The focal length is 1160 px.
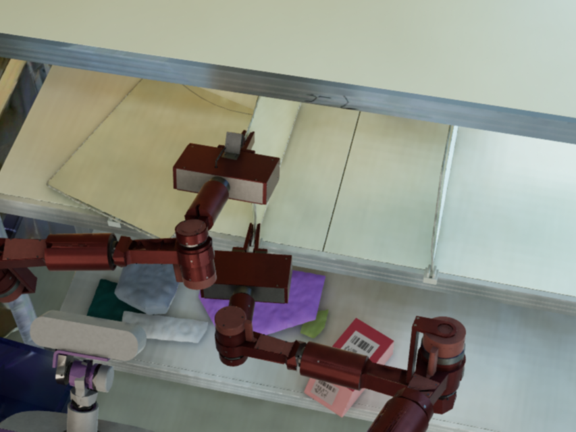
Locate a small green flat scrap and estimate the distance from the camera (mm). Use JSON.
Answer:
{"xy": [320, 320], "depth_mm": 2838}

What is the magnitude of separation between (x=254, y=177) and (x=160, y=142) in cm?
56.6

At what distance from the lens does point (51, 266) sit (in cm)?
182.8

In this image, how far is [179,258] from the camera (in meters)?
1.80

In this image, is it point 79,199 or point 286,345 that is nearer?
point 286,345

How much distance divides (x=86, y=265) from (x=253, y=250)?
42.9 cm

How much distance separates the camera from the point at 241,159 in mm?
1937

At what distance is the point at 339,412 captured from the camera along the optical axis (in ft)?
8.82

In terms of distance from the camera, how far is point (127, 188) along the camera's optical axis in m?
2.33

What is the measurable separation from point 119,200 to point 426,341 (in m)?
0.77

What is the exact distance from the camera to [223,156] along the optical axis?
1.94m

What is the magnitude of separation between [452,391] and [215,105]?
904 millimetres

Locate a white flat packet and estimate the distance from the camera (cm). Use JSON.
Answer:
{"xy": [192, 334], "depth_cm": 281.3}

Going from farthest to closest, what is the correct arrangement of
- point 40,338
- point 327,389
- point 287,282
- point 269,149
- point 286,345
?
point 327,389, point 269,149, point 287,282, point 286,345, point 40,338

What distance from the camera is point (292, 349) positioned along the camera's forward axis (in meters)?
1.95

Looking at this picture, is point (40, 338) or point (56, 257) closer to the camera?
point (40, 338)

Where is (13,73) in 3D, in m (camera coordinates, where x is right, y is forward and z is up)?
(-0.576, 2.427, 0.299)

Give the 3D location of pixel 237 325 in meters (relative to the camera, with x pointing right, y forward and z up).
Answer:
(-0.085, 1.940, -0.183)

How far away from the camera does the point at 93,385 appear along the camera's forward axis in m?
1.60
